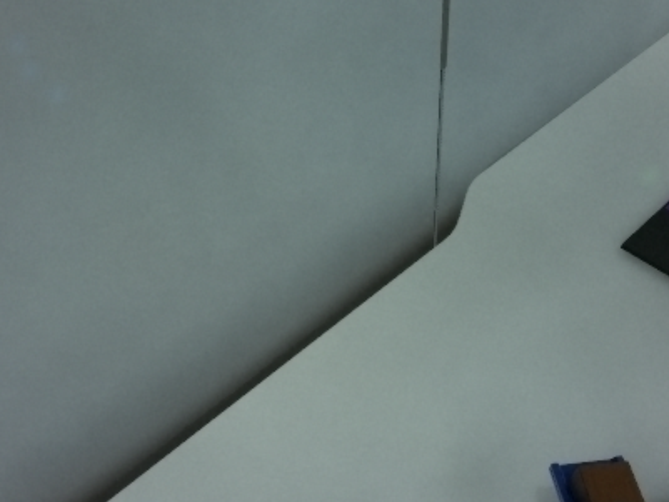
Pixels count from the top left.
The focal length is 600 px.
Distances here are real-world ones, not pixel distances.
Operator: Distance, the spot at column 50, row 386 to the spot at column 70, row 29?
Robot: 6.9 in.
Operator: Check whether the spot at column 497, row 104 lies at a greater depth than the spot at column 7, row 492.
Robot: Yes.
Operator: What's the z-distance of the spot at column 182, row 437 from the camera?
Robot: 15.4 in.
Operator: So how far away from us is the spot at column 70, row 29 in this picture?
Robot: 7.7 in.
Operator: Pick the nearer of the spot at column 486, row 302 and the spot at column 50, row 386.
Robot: The spot at column 50, row 386.
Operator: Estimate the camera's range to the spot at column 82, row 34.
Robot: 7.8 in.
